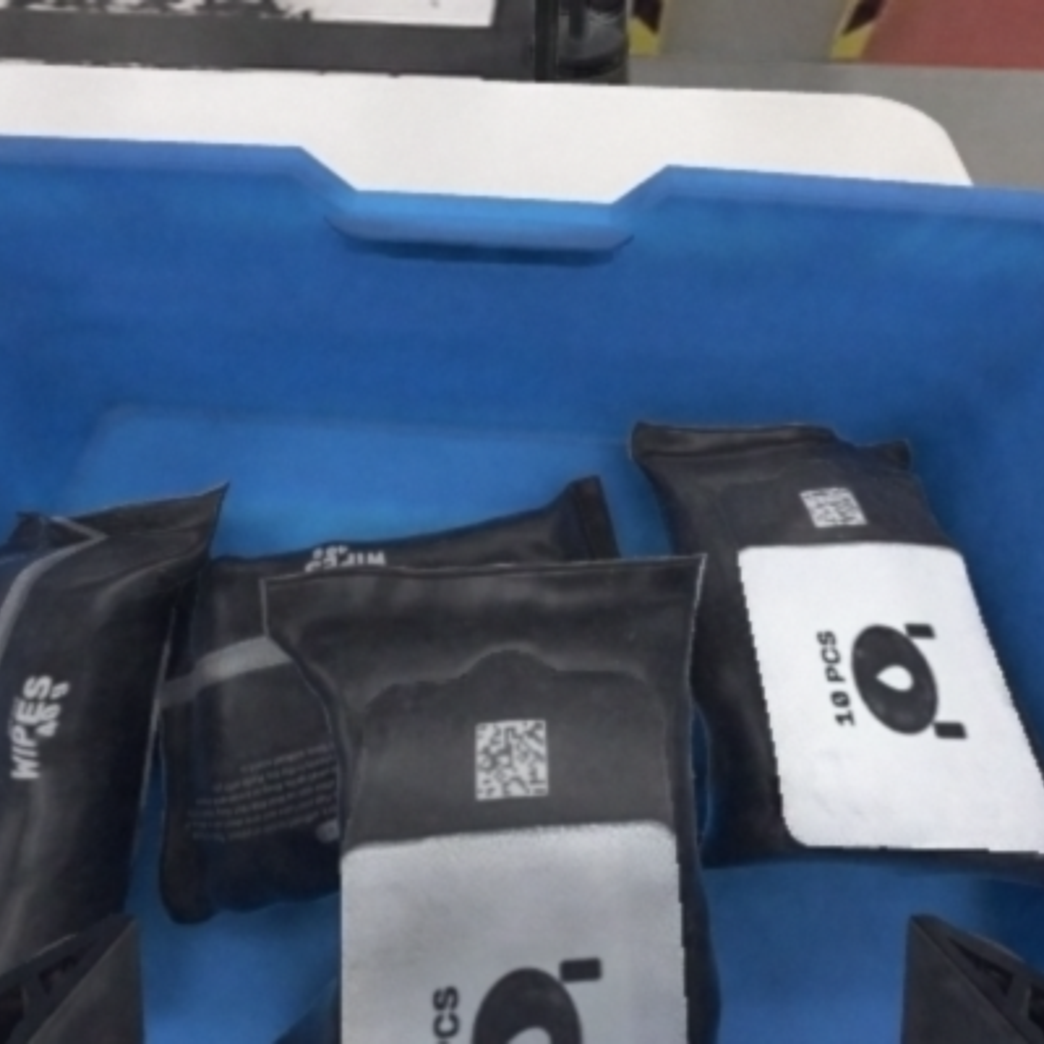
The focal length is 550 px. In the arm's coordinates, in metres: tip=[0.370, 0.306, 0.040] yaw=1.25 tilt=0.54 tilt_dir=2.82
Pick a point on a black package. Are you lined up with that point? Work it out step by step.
Black package: at (502, 886)
Where the gripper would land: (518, 897)
Error right in the picture ≈ -0.003 m
Error up in the picture ≈ 0.001 m
Picture right, in the arm's axes = (cos(yaw), sin(yaw)) = (cos(1.25), sin(1.25)) = (0.315, 0.949)
Picture up, in the arm's axes = (-sin(yaw), cos(yaw)) = (-0.949, 0.315)
Move = error right · picture right + error up · picture up = -0.003 · (0.315, 0.949) + 0.001 · (-0.949, 0.315) = (-0.002, -0.003) m
Goal = tip + move = (0.370, 0.306) + (-0.002, -0.003) = (0.368, 0.303) m
Distance to move = √((-0.002)² + (-0.003)²) = 0.004 m
Lined up (within 0.02 m)? 0.004 < 0.02, so yes
